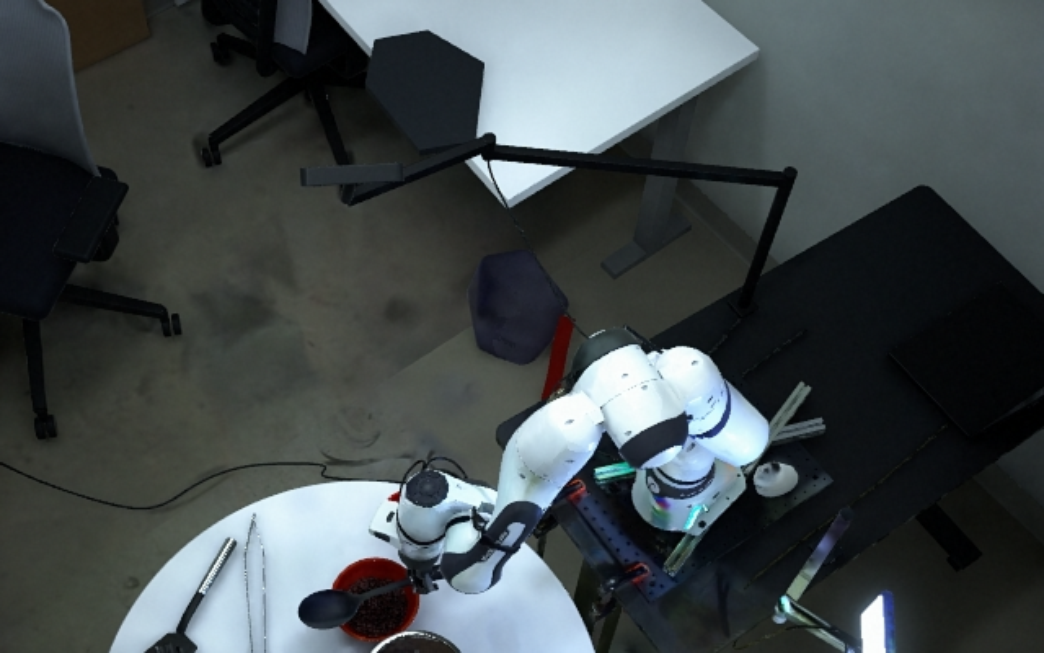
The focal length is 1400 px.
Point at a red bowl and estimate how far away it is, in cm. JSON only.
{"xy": [372, 565], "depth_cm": 261.2}
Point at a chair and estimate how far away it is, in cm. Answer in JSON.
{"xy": [273, 35], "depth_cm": 366.2}
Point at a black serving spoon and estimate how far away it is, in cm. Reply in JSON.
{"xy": [330, 613], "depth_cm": 248.3}
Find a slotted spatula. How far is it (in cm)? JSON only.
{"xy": [217, 567], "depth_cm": 261.3}
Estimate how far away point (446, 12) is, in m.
3.467
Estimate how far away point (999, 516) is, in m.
3.624
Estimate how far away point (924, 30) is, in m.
3.019
